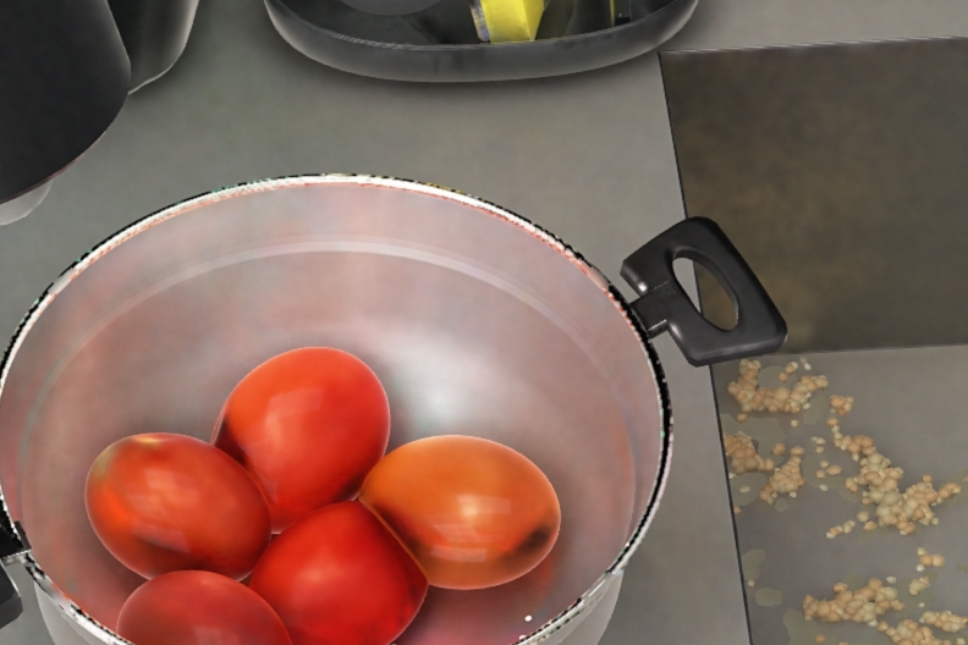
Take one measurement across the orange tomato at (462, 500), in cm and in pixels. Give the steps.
Actual size ≈ 6.7 cm
Edges: (413, 441), (524, 574)
Size in the image = sqrt((524 - 413)^2 + (574 - 441)^2) = 173 px
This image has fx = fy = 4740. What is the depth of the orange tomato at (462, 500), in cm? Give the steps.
Depth = focal length * actual size / size in the image = 4740 * 6.7 / 173 = 183.6 cm
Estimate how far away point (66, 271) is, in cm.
171.3
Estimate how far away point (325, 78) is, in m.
1.971
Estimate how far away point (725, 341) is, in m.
1.688
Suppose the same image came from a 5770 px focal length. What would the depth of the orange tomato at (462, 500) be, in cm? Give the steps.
Depth = focal length * actual size / size in the image = 5770 * 6.7 / 173 = 223.5 cm
